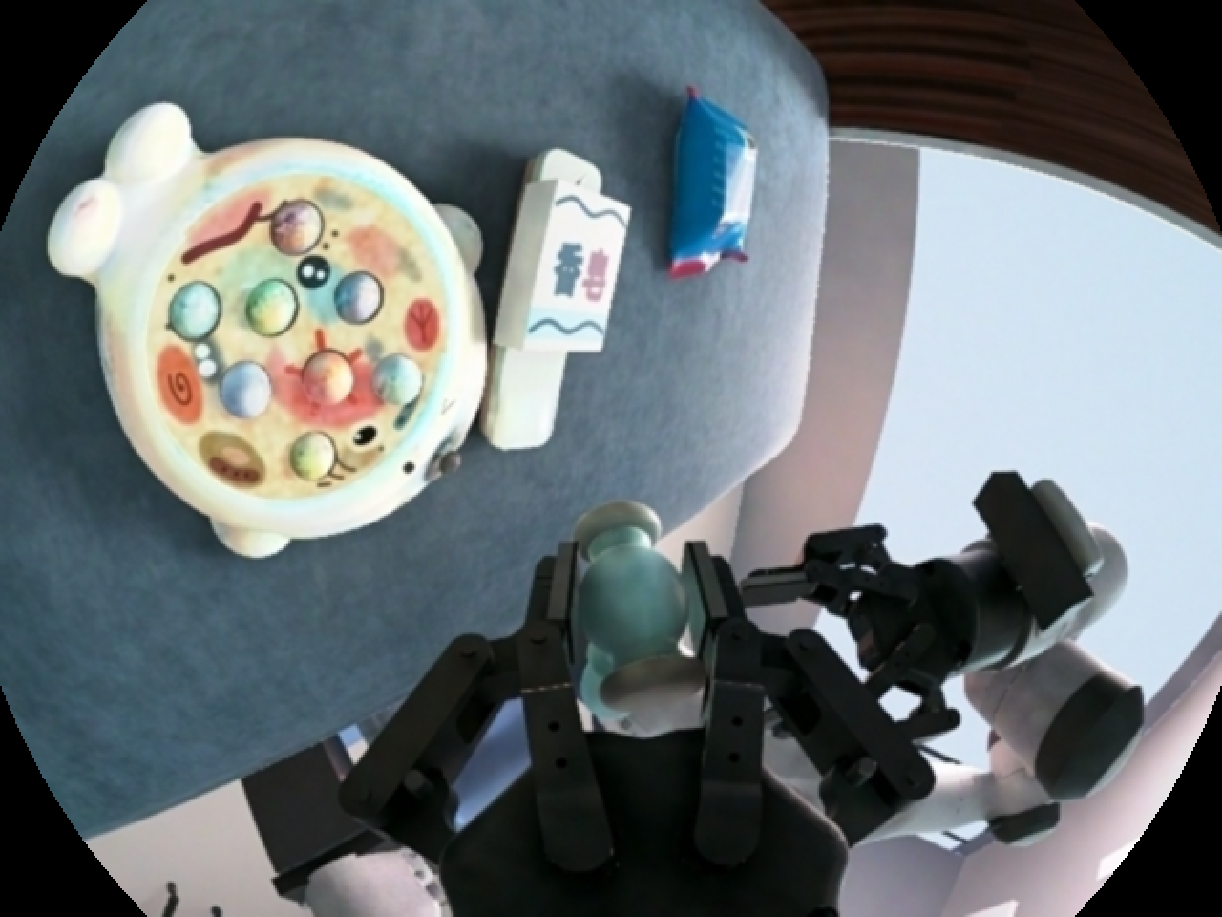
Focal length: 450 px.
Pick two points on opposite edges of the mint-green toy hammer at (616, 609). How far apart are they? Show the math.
Real size ≈ 3.6 cm
Edges: (578, 618), (687, 593)
Size in pixels = √((687 - 578)² + (618 - 593)²) = 112 px
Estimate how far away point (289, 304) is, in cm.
14.2
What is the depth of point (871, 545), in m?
0.23
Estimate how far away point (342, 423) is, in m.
0.18
